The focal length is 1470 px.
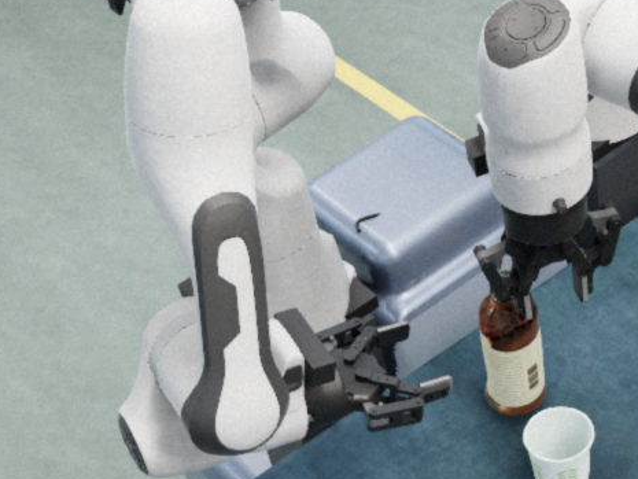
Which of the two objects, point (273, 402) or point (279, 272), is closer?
point (273, 402)

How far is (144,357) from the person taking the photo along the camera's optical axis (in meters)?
1.406

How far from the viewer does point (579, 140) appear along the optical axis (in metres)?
1.252

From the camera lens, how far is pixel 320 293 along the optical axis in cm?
174.9

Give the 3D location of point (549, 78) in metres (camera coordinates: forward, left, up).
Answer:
(1.183, -0.181, 0.125)

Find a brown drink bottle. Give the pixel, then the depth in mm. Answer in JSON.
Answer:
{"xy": [511, 341], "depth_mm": 1558}

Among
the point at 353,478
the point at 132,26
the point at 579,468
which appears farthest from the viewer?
the point at 353,478

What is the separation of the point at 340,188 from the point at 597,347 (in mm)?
419

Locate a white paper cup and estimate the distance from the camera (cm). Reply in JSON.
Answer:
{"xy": [568, 453], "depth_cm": 159.0}

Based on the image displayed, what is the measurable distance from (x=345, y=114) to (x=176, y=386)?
78.48 inches

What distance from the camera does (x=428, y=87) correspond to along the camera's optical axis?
10.817 ft

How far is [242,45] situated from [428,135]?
773mm

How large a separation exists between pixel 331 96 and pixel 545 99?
7.091ft

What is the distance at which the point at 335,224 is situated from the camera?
1.907m

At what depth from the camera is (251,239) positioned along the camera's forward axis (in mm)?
1266

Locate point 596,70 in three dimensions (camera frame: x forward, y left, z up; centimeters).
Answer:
(123.8, -22.7, 13.8)

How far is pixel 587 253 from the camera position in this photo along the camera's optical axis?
4.618 ft

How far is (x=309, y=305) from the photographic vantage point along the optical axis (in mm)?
1745
